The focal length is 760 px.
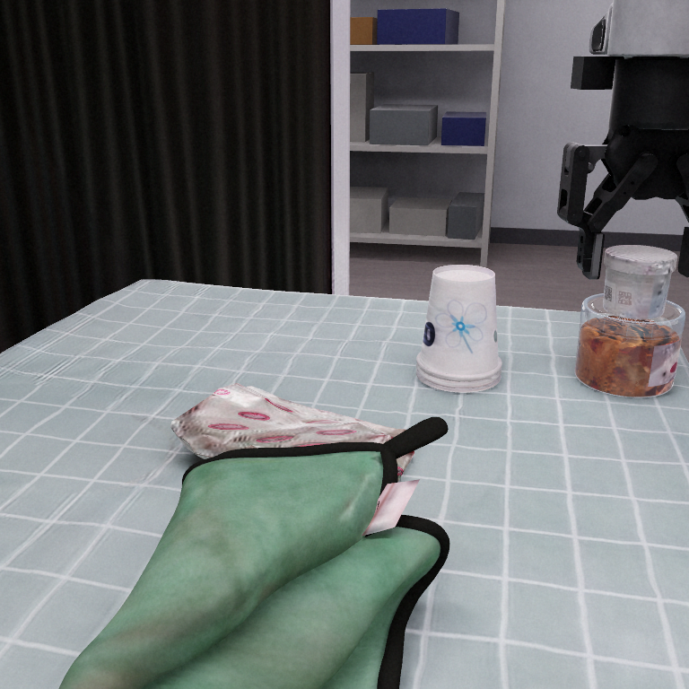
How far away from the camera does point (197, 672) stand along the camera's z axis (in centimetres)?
30.4

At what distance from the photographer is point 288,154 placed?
3.543 feet

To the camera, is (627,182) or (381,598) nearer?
(381,598)

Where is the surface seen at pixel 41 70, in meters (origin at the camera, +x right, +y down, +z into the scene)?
(-0.362, -0.328, 0.905)

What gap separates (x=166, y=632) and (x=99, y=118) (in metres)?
0.805

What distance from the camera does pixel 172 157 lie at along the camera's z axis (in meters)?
1.007

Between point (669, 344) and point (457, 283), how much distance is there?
0.177 meters

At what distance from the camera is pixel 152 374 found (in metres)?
0.667

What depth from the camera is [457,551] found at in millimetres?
432

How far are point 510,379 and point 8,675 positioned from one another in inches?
17.50

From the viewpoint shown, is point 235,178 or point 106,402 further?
point 235,178

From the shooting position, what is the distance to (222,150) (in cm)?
103.4

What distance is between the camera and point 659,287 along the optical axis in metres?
0.593

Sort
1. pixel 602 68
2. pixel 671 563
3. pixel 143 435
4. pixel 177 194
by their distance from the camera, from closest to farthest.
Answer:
pixel 671 563 → pixel 143 435 → pixel 602 68 → pixel 177 194

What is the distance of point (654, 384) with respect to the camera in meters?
0.615

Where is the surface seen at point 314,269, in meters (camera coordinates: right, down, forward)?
(-0.046, -0.115, 1.159)

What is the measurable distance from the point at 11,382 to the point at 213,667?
16.89 inches
